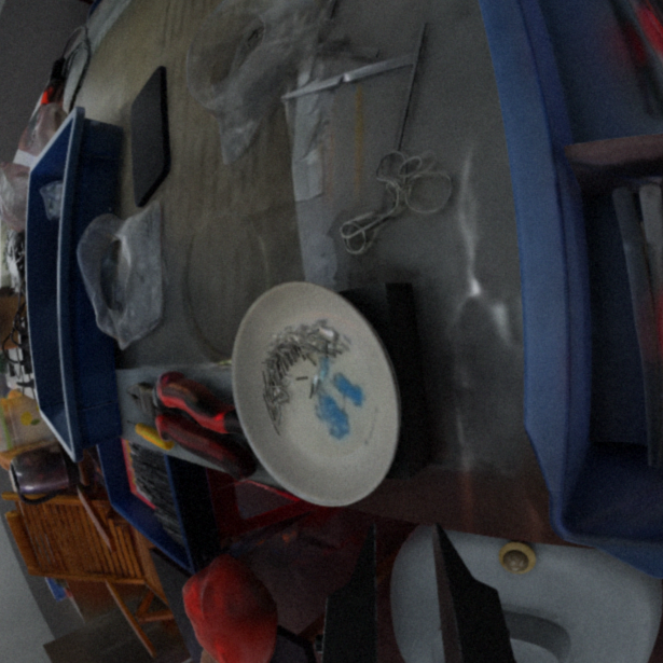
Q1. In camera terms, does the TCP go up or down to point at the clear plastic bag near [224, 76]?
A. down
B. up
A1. B

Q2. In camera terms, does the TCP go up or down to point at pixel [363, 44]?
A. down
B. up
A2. B

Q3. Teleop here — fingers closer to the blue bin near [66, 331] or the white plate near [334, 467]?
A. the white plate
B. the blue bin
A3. A

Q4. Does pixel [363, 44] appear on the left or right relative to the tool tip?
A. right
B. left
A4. B

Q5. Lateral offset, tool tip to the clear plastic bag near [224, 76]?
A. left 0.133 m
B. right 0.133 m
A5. A

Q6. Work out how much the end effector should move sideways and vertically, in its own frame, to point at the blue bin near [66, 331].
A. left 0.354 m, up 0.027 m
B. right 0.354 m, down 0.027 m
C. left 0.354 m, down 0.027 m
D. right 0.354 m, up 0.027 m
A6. C

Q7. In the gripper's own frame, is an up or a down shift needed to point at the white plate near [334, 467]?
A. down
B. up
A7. A

